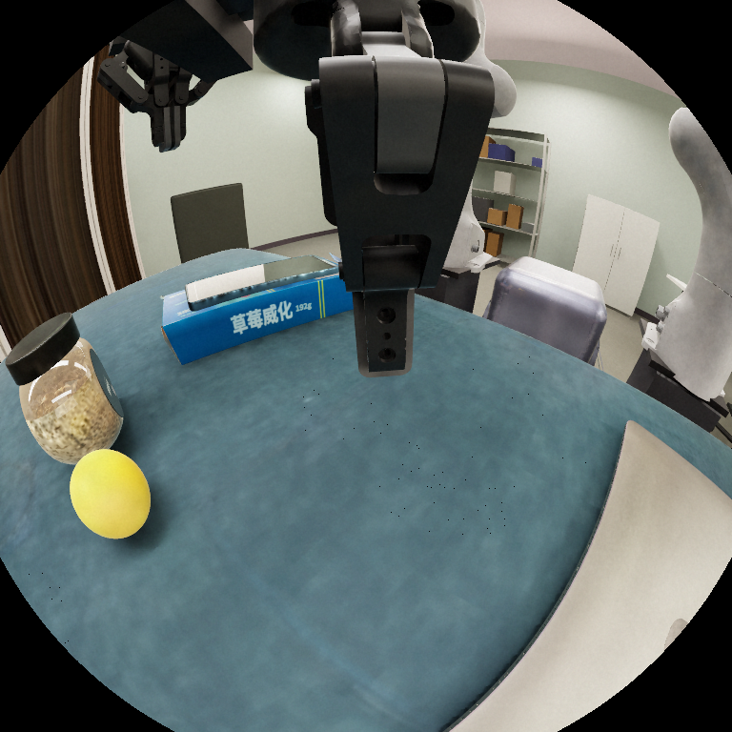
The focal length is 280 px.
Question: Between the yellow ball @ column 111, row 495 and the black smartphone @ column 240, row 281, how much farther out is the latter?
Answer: Approximately 177 mm.

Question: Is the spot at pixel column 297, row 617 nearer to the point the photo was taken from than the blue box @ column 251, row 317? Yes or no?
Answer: yes

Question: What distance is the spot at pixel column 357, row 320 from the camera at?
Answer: Its depth is about 103 mm.

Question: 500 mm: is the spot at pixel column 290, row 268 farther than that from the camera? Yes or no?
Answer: no

